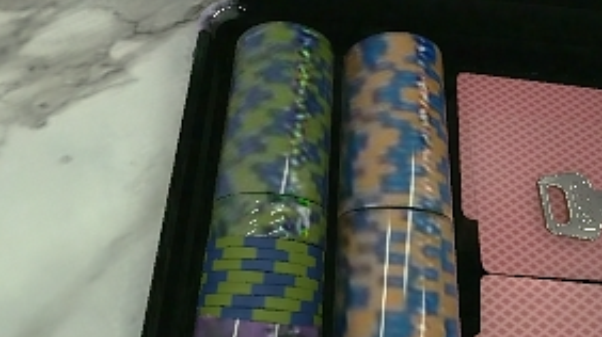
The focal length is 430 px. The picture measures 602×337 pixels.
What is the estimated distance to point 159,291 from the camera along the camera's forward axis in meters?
0.129

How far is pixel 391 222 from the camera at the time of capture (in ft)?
0.429

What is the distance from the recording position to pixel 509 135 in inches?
6.63

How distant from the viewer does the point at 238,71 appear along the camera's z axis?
156mm

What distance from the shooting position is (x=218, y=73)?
195 mm

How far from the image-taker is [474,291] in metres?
0.160

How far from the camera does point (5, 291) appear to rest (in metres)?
0.162

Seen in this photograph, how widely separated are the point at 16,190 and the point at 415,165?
0.522ft

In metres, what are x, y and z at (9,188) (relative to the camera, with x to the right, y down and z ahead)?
(-0.120, 0.008, 0.176)

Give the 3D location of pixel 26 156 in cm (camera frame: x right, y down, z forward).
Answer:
(-11.6, -0.5, 18.2)

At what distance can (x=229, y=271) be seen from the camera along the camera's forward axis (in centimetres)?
12.4

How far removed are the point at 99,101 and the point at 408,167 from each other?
0.463ft

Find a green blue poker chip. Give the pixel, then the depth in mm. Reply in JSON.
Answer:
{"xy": [223, 274], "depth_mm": 125}
